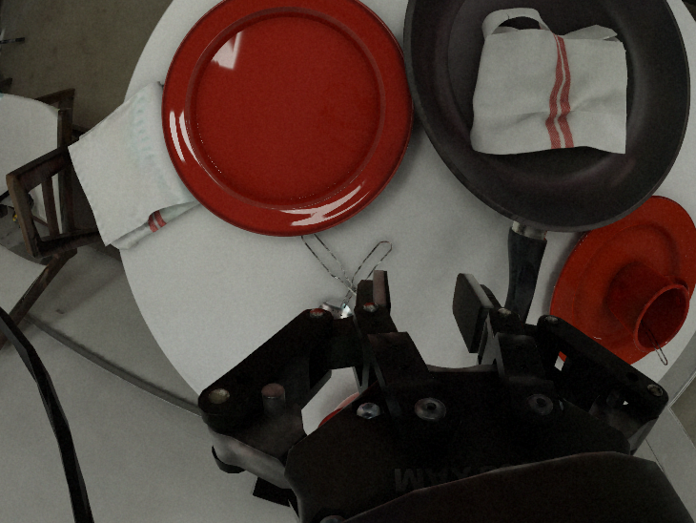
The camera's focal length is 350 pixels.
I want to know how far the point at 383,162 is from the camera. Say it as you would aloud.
Thirty-two centimetres
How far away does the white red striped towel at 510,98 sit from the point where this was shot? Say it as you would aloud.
Twenty-eight centimetres
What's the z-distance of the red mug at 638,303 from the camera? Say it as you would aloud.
Thirty centimetres
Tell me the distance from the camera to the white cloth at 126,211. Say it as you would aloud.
Thirty-seven centimetres
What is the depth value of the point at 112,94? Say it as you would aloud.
One hundred one centimetres
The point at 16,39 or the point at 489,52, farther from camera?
The point at 16,39
